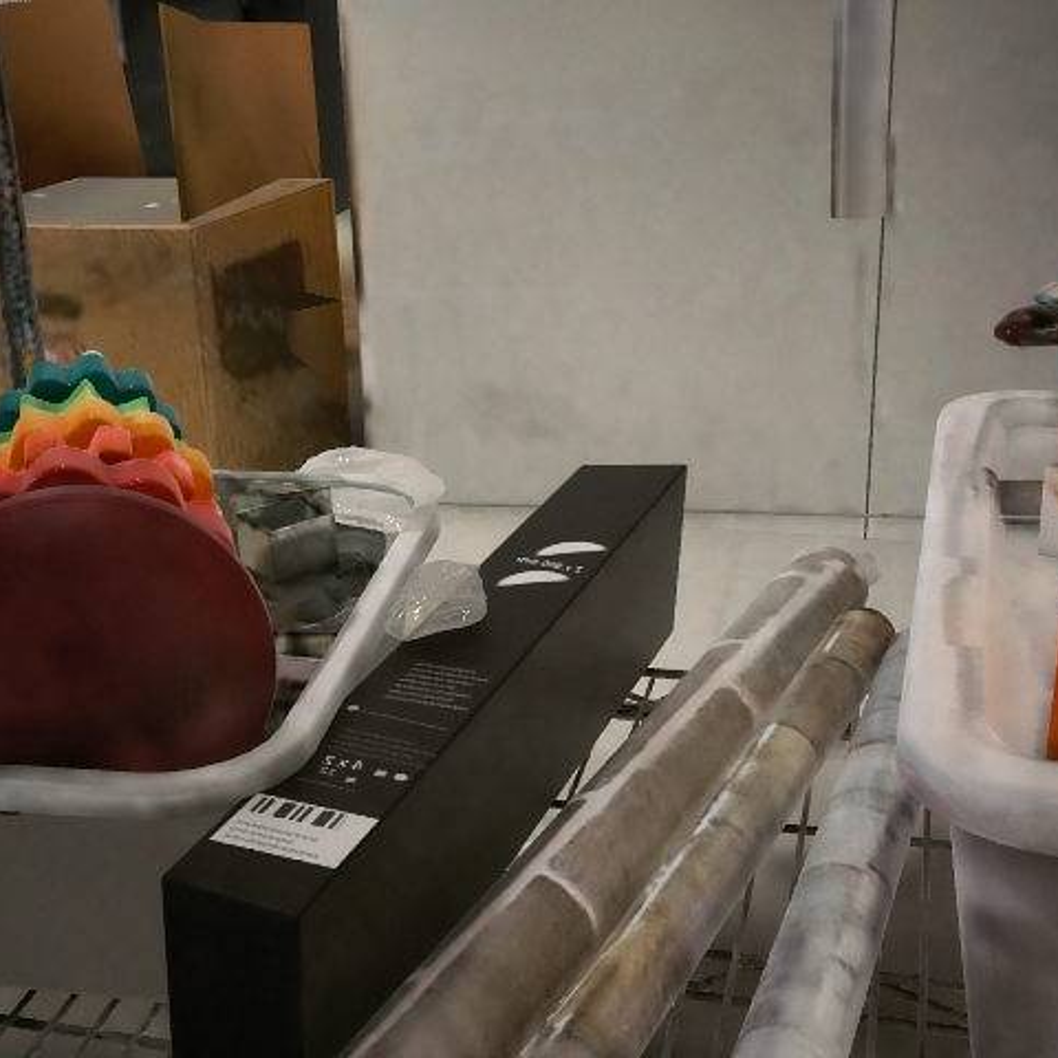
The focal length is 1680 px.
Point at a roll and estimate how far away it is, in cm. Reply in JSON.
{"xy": [807, 721], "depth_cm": 82.4}
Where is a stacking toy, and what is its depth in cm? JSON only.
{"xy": [78, 600], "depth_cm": 64.6}
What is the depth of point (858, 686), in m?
0.870
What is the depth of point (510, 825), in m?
0.791
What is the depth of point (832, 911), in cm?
67.6
